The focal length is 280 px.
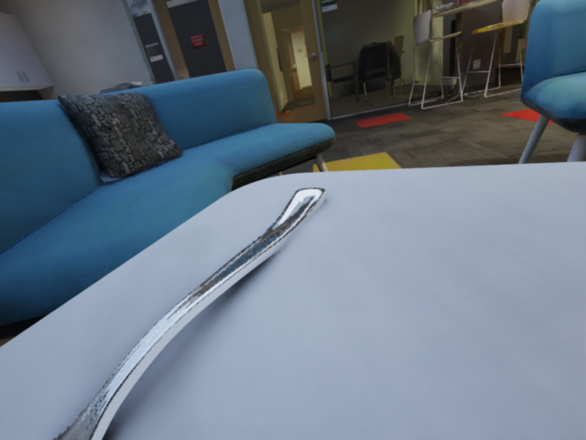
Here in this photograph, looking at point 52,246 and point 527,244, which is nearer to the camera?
point 527,244

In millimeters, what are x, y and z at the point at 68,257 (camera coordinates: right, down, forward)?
(-456, 76, 575)

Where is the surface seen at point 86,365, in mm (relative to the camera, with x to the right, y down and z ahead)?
(-56, 39, 76)

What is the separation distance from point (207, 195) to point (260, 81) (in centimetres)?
117.5

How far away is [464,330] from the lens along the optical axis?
63 millimetres

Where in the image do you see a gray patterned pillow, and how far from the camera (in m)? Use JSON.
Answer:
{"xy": [130, 133], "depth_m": 1.176}

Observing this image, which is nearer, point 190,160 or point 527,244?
point 527,244

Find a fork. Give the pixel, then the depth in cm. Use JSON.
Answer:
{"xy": [202, 296], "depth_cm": 7.8}

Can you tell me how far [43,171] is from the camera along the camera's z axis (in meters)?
0.860

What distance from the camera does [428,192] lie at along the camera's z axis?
126 mm

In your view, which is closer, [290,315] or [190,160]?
[290,315]

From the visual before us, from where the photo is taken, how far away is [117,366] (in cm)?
7.3

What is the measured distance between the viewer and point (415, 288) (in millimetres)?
76

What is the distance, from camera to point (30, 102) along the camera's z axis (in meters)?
0.964

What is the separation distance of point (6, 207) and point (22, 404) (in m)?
0.916

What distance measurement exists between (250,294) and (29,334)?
0.075m

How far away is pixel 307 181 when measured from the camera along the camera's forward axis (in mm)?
172

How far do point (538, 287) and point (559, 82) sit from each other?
1.655 m

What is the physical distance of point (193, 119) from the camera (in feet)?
4.949
